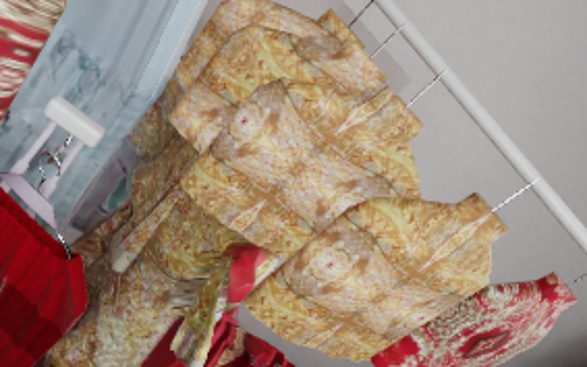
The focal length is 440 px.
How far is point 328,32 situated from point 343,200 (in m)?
0.36

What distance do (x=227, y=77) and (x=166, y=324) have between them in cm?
50.9

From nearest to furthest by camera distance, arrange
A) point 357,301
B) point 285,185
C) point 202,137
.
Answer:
point 357,301 < point 285,185 < point 202,137

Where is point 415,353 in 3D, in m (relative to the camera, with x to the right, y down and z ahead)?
(0.255, 0.355, 0.880)

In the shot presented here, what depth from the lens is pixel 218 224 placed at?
837 millimetres

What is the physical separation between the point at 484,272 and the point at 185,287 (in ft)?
1.92

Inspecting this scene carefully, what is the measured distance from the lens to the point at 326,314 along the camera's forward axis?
739 millimetres

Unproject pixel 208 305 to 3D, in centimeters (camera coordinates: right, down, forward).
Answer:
(-14.5, 21.0, 72.4)

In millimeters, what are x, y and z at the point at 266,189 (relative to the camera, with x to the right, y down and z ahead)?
(-48, 17, 790)

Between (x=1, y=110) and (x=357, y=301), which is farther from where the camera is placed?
(x=357, y=301)

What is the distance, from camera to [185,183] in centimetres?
79.9

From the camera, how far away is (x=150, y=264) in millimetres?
896

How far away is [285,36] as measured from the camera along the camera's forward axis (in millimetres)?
844

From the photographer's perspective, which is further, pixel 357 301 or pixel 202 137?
pixel 202 137

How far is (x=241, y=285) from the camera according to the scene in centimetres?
83.6

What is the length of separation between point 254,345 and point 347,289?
335 millimetres

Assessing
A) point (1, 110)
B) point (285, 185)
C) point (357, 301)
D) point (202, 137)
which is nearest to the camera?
point (1, 110)

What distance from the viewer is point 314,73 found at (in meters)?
0.86

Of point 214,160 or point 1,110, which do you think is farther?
point 214,160

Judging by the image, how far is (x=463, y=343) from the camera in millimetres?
873

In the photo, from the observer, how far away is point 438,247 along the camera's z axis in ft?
2.33

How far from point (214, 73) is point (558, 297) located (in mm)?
812

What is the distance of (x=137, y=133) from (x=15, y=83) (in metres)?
0.66
